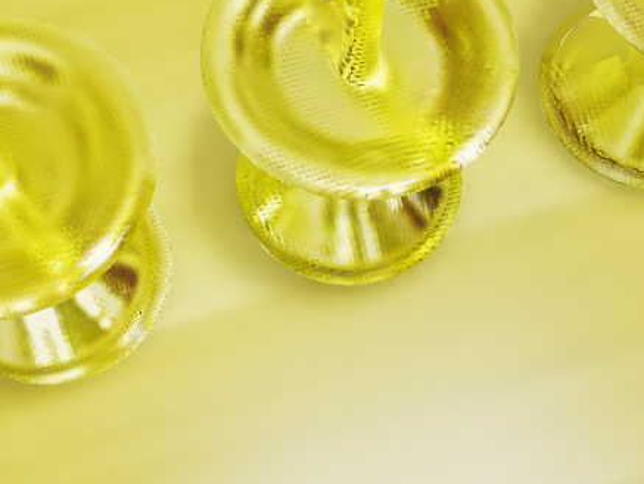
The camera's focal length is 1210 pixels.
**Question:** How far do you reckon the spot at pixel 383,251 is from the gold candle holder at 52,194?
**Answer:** Approx. 100 mm.

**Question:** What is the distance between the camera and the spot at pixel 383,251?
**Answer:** Approx. 332 mm.

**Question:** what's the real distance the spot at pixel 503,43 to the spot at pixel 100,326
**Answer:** Approx. 129 mm.

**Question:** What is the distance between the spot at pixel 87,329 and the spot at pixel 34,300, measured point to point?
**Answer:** Approx. 67 mm.

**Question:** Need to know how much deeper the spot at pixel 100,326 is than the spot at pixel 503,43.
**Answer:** Approx. 45 mm.

